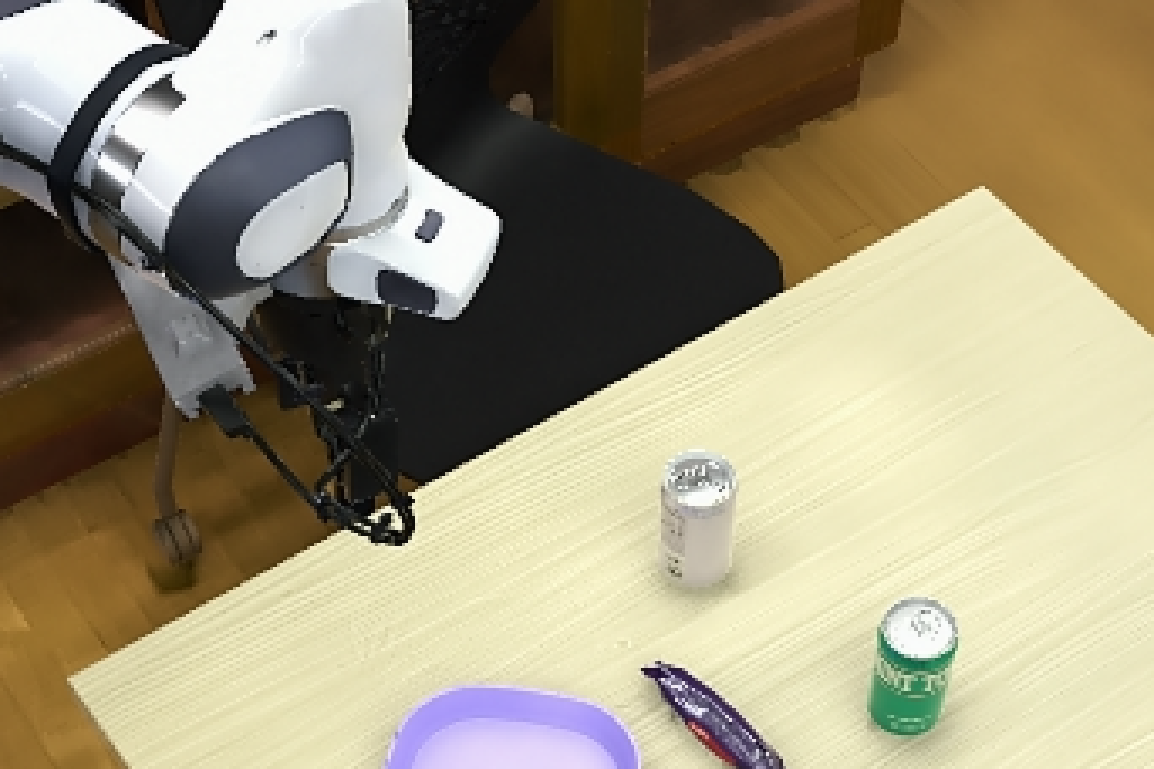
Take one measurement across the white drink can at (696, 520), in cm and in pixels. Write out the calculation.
Physical size ≈ 10.8 cm
Opposite edges: (690, 586), (703, 449)
Apparent size = √((703 − 690)² + (586 − 449)²) = 138 px
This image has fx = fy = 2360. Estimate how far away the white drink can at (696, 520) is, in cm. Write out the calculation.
Distance from the camera = focal length × physical size ÷ apparent size = 2360 × 10.8 ÷ 138 = 184.7 cm
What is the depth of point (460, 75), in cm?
243.5
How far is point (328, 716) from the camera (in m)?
1.743
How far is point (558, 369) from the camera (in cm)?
231.7
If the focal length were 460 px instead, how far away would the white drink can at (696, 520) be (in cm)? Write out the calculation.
Distance from the camera = focal length × physical size ÷ apparent size = 460 × 10.8 ÷ 138 = 36.0 cm
